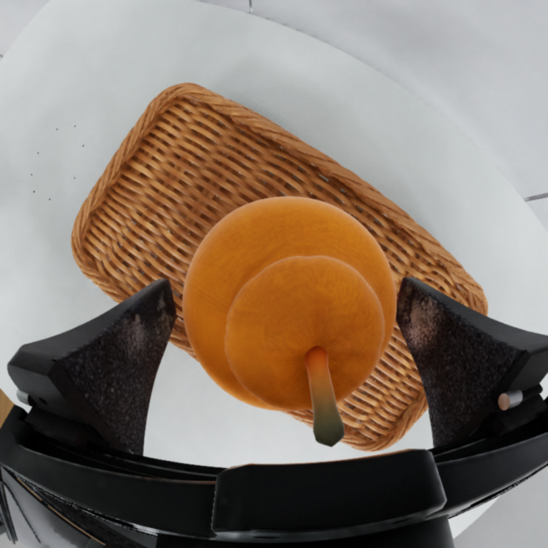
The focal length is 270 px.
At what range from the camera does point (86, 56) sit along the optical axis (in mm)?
196

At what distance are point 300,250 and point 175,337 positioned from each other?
0.091 m

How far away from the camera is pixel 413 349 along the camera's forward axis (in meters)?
0.097

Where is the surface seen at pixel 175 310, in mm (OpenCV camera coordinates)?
(-44, 16, 114)

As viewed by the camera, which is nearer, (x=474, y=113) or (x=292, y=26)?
(x=474, y=113)

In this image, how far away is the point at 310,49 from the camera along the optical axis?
0.655 ft

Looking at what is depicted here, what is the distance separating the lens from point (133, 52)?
19.8 centimetres

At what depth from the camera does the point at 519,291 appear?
219mm

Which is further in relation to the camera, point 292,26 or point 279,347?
point 292,26

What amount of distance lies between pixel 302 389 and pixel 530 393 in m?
0.068

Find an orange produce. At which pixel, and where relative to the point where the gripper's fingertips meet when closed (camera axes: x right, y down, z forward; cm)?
(319, 296), offset (0.3, -0.3, -5.8)

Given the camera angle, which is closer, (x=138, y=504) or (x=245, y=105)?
(x=138, y=504)

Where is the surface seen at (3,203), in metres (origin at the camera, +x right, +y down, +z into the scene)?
(-0.340, -0.088, 0.211)

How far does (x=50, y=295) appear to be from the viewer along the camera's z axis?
0.220 m

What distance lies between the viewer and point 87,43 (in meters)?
0.194

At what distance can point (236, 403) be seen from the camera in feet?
0.746

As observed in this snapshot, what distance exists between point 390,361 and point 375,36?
11.22 inches
